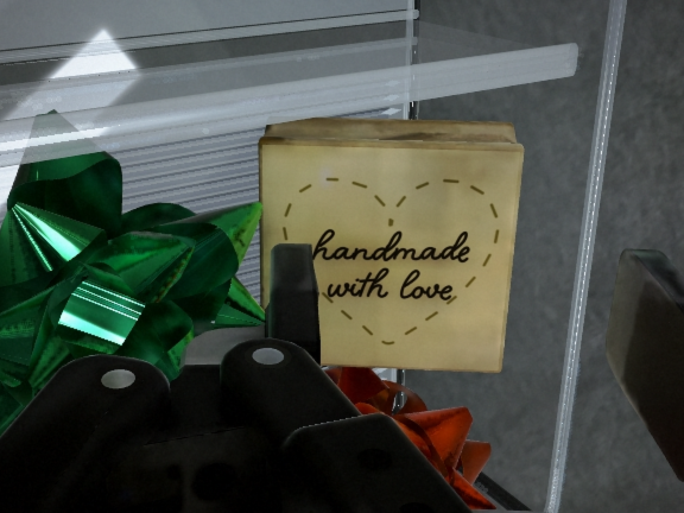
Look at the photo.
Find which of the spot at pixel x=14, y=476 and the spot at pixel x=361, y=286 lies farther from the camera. The spot at pixel x=361, y=286
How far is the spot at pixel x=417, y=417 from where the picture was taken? 20.9 cm
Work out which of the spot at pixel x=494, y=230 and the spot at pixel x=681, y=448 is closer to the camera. The spot at pixel x=681, y=448
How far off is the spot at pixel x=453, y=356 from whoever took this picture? 20.2 cm
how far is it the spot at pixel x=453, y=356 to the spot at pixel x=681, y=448 6.6 cm
